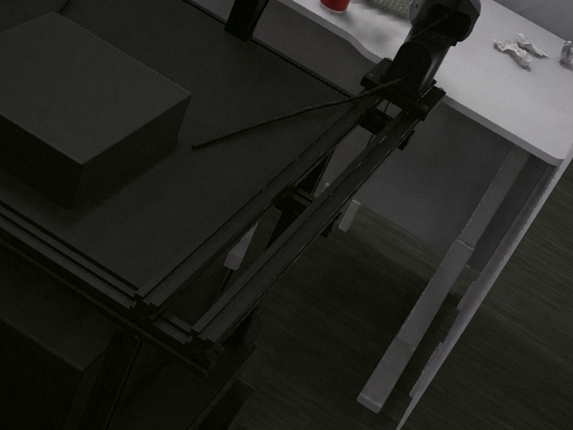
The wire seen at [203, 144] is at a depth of 4.6 ft.
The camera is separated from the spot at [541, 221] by 10.4 ft.
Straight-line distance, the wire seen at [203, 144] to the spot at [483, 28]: 3.2 ft.
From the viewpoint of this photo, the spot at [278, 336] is 7.5 ft away.
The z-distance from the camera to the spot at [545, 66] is 6.9 ft.
